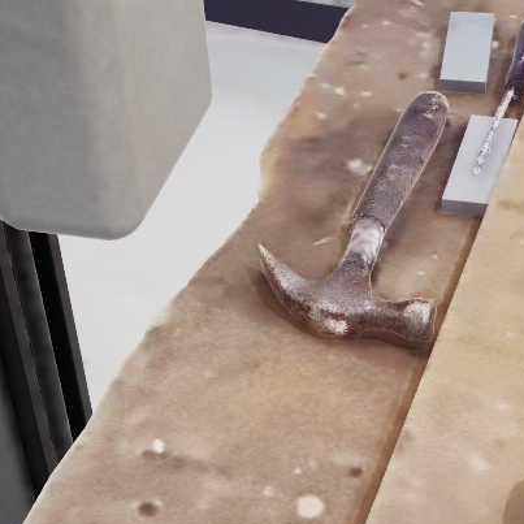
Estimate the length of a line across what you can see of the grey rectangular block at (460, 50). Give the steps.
Physical size ~ 3.6 cm
Edge pixels: (444, 49), (489, 54)
Size in the image = sqrt((489 - 444)**2 + (54 - 49)**2) = 45 px
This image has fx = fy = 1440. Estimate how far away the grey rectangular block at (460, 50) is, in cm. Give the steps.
Depth = focal length * physical size / size in the image = 1440 * 3.6 / 45 = 115.2 cm
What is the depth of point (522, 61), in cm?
108.8
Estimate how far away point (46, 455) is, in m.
1.033
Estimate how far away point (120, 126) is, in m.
0.788
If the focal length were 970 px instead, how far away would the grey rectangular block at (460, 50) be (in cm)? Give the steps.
Depth = focal length * physical size / size in the image = 970 * 3.6 / 45 = 77.6 cm
